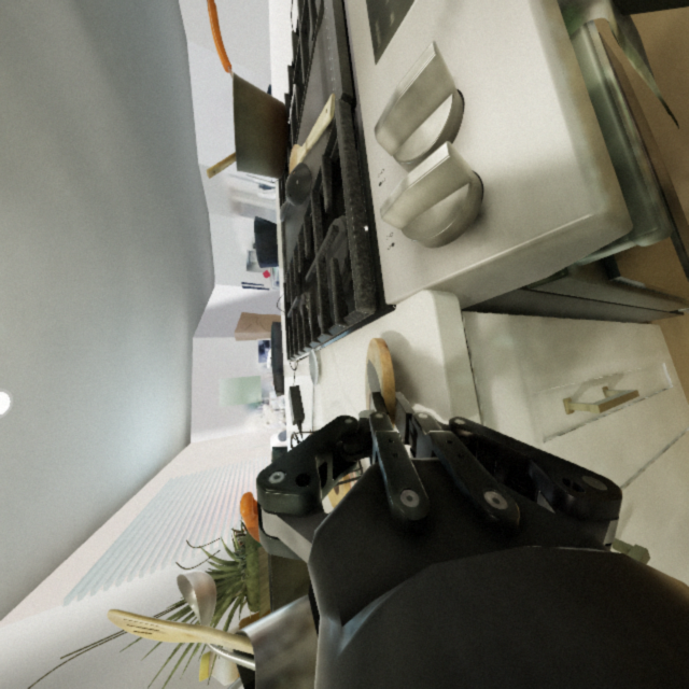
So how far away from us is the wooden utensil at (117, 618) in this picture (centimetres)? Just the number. 21.0
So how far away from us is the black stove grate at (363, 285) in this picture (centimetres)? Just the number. 20.5
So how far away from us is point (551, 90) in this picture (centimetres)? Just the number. 11.0
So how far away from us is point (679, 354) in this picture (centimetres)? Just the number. 54.3
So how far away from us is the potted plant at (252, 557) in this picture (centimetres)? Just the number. 54.3
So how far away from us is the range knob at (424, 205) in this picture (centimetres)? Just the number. 14.1
